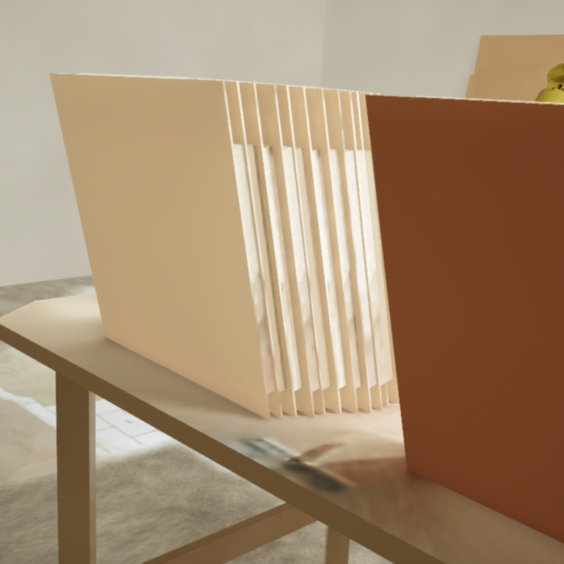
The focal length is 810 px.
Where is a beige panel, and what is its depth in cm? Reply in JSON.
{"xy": [202, 262], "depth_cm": 108.2}
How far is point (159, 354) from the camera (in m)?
1.264
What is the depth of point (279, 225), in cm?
101.1
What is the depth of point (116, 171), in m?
1.179
